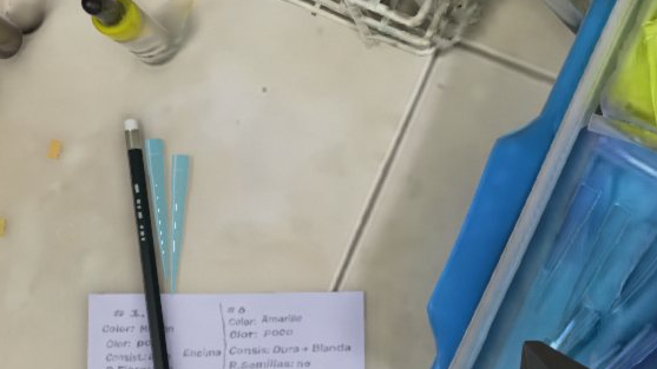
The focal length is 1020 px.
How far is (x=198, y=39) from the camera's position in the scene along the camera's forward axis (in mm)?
517

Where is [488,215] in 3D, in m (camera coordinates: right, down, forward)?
(0.071, 0.014, 0.453)

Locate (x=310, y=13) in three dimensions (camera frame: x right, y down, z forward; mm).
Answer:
(-9, -85, 509)

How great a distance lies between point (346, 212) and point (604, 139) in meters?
0.129

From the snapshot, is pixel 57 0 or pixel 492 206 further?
pixel 57 0

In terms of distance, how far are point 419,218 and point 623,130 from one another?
0.118 meters

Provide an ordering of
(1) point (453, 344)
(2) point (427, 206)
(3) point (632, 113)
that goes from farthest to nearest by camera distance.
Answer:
(2) point (427, 206) > (1) point (453, 344) > (3) point (632, 113)

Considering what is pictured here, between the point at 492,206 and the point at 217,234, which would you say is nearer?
the point at 492,206

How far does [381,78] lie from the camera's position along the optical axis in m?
0.500

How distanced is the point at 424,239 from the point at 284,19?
130mm

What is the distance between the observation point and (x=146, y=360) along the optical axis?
499mm

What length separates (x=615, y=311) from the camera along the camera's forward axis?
0.418 meters

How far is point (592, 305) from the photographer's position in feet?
1.374

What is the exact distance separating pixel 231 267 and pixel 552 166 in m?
0.174

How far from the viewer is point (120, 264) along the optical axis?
1.670 feet

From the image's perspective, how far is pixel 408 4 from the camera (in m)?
0.502

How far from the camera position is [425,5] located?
42.0cm
